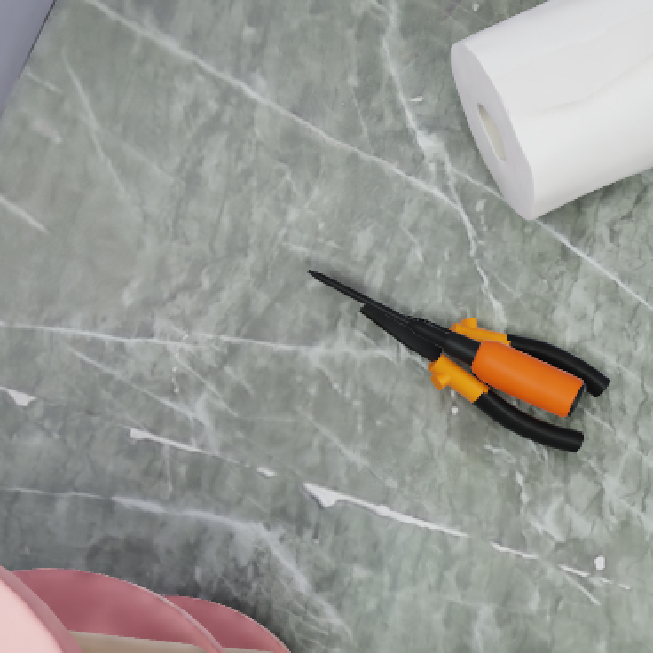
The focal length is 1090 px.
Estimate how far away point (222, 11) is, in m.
0.720
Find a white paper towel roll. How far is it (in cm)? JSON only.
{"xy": [572, 121], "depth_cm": 58.5}
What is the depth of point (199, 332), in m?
0.662
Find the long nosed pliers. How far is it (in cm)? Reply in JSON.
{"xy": [471, 391], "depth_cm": 63.3}
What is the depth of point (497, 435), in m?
0.640
